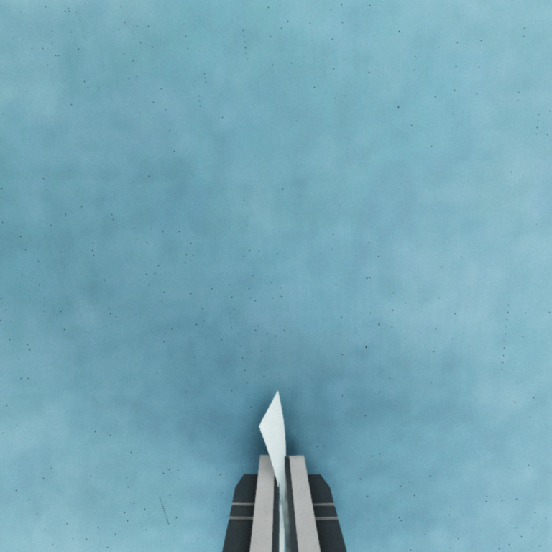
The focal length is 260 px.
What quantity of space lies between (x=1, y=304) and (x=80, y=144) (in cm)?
6.4

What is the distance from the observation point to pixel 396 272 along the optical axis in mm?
94

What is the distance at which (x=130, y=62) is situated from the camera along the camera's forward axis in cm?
9.0

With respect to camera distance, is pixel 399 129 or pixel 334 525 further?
pixel 399 129

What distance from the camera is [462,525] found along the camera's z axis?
10.0 centimetres

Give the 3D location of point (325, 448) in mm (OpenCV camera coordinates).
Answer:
(18, 64, 98)

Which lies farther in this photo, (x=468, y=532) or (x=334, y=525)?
(x=468, y=532)

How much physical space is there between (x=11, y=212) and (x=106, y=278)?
0.040 meters

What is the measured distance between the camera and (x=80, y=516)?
9.9cm

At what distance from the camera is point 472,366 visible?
96 millimetres

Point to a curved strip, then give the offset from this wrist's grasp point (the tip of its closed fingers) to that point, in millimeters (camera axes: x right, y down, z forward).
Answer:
(272, 440), offset (-3, -22, -5)

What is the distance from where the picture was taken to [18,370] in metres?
0.096

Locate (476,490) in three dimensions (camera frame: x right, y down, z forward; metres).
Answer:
(0.075, 0.080, 0.099)

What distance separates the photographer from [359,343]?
0.096 m

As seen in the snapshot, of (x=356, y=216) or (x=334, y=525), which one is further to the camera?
(x=356, y=216)

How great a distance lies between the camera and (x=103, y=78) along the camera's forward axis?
9.0cm

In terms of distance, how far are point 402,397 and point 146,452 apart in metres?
0.097
